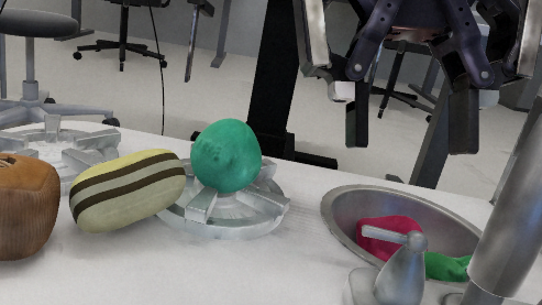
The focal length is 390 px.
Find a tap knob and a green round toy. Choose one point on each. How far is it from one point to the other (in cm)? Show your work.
Tap knob: pixel (402, 280), depth ≈ 24.3 cm
Green round toy: pixel (219, 145), depth ≈ 33.7 cm
Offset in the image plane ≈ 13.9 cm
Depth offset = 33.7 - 24.3 = 9.4 cm
Straight-line distance = √(offset in the image plane² + depth offset²) = √(13.9² + 9.4²) = 16.8 cm
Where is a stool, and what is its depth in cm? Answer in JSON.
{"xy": [17, 112], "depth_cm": 137.0}
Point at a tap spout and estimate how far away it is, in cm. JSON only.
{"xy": [537, 202], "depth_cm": 15.1}
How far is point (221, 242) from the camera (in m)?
0.315
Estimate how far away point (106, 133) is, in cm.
41.9
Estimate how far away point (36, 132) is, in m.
0.430
